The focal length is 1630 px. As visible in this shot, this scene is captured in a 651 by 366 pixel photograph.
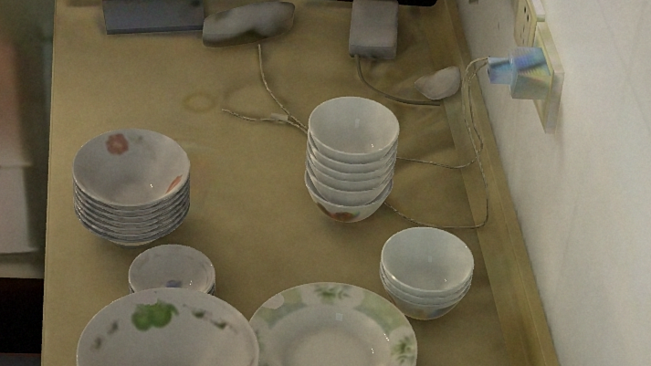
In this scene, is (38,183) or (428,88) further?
(38,183)

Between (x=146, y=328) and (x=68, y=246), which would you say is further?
(x=68, y=246)

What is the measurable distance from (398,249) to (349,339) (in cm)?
14.5

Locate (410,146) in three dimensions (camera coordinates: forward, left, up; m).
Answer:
(2.276, -0.119, 0.051)

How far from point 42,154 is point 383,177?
881 millimetres

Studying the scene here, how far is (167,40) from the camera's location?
2.423 m

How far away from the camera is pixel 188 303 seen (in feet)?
6.102

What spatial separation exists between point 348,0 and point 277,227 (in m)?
0.529

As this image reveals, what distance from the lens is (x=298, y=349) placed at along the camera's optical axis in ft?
6.332

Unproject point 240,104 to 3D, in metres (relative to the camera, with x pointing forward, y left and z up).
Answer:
(2.322, 0.121, 0.112)

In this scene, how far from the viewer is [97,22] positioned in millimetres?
2446

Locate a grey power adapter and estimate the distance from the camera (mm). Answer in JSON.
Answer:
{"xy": [383, 24], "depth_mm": 2443}

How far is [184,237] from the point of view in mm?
2111

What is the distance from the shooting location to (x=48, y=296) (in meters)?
2.015

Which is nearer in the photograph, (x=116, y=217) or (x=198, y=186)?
(x=116, y=217)

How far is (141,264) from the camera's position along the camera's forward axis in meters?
1.997

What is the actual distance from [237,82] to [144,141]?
306 millimetres

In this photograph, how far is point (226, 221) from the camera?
2139mm
